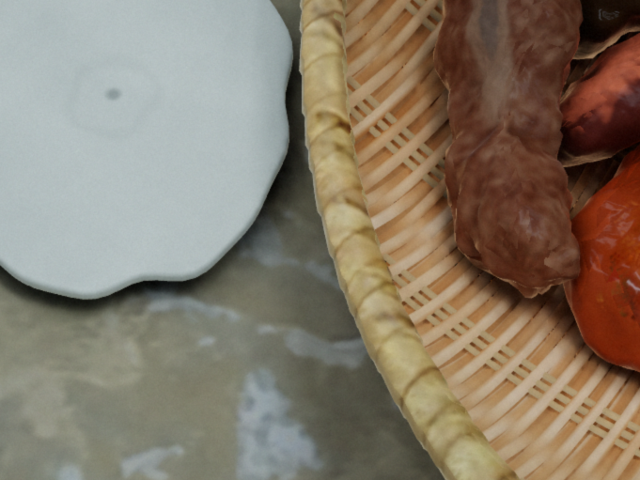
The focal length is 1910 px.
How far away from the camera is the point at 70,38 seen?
395mm

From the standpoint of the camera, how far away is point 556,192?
338 mm

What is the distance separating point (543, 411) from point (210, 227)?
8.1 cm

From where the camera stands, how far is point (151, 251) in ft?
1.20

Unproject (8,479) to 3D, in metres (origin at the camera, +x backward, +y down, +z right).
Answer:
(-0.349, 0.044, -0.057)

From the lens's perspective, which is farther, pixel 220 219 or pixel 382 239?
pixel 220 219

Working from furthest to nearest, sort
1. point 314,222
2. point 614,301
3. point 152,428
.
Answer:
point 314,222
point 152,428
point 614,301

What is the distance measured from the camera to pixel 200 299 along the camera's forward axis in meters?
0.37

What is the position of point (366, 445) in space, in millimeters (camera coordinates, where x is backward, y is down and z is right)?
(-351, 38, 9)

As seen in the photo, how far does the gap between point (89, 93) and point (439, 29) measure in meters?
0.07

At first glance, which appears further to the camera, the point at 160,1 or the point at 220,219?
the point at 160,1

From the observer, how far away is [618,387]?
13.34 inches

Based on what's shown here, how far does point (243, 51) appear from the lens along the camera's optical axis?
392mm

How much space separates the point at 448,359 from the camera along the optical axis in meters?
0.32

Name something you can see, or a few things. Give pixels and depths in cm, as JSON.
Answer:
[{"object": "long reddish-brown meat", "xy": [526, 212], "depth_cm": 32.9}]

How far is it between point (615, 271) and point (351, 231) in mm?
48

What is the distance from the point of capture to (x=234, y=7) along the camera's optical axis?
399 mm

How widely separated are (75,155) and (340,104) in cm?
6.1
